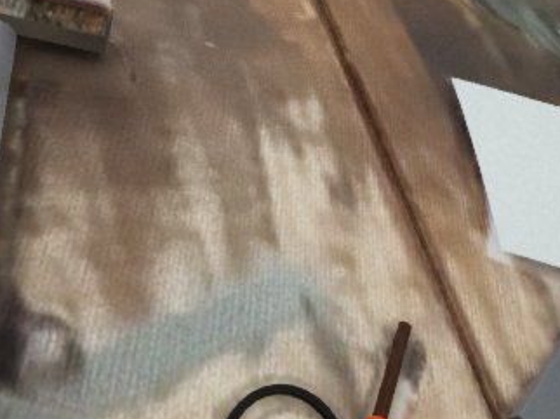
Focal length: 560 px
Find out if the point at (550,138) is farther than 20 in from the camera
no

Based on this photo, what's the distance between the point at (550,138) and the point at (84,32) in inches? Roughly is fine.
A straight line from the point at (550,138) to the point at (84,32) would be 13 in long.

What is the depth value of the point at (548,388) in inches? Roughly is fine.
The camera sees the point at (548,388) at a depth of 12 in.

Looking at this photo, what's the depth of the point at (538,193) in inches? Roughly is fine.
The camera is separated from the point at (538,193) by 15 in.

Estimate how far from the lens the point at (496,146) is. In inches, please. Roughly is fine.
The distance between the camera and the point at (496,146) comes out to 16 in.

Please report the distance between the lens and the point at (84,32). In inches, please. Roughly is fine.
Measured from the camera, the point at (84,32) is 11 in away.

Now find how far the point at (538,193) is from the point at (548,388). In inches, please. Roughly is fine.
The distance of the point at (548,388) from the point at (538,193) is about 5 in.

